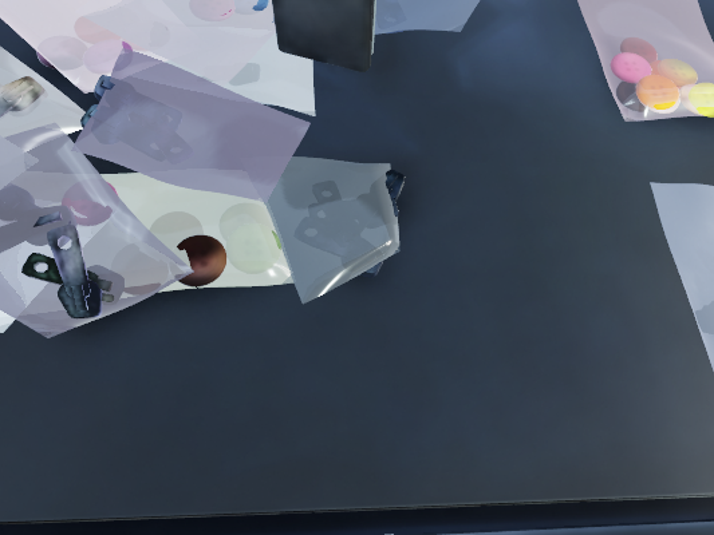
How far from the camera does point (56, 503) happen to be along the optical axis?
138mm

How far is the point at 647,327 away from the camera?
6.74 inches

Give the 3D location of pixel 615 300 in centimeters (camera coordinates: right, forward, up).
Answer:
(7.7, 17.5, -1.0)

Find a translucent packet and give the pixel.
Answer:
[239,228]

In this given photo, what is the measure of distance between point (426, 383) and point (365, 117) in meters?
0.10

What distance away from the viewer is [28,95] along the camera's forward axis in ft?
0.56

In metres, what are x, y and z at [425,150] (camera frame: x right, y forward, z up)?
(0.023, 0.197, 0.039)

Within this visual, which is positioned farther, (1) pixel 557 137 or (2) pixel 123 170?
(1) pixel 557 137

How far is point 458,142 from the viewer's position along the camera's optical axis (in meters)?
0.20

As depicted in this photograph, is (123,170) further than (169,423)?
Yes

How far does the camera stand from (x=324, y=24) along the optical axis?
133 mm

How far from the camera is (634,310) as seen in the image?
174 mm

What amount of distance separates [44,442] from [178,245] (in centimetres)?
5.7

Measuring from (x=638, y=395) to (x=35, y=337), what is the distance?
16.1 centimetres

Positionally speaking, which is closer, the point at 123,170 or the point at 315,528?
the point at 315,528

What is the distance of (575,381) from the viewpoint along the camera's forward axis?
16.1 centimetres

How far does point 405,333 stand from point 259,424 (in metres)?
0.05

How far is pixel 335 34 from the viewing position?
13.4 cm
